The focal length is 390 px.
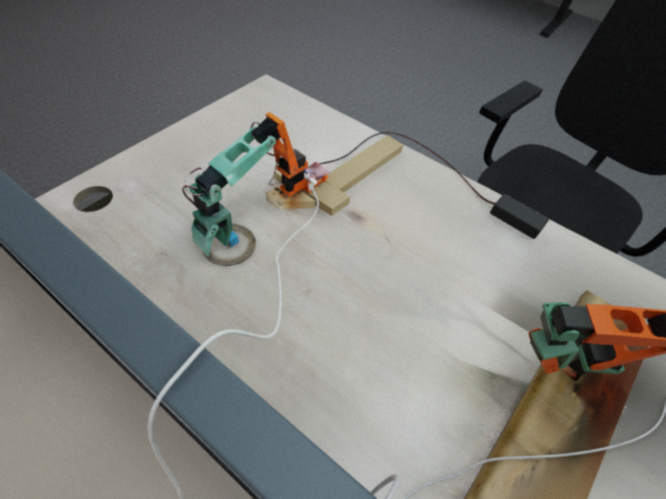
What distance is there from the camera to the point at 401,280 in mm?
756

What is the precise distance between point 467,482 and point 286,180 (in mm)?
597

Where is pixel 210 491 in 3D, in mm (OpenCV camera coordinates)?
(-165, 326, 526)

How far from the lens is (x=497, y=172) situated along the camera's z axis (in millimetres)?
1359

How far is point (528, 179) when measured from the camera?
53.12 inches

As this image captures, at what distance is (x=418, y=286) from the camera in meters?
0.751

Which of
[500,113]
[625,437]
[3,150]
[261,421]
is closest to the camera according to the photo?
[261,421]

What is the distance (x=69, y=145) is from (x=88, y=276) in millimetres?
2079

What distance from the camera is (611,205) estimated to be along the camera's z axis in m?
1.302

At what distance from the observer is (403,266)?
776 mm

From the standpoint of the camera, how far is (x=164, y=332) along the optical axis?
0.979ft

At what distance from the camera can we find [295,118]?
3.424ft

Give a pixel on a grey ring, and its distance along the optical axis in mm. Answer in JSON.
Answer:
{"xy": [214, 259], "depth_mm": 748}

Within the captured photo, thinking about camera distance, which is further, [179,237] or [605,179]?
[605,179]

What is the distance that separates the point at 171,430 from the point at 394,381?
13.54 inches

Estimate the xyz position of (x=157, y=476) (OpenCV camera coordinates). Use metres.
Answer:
(-0.239, 0.308, 0.532)

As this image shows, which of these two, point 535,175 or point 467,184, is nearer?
point 467,184

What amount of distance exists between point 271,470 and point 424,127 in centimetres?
229.6
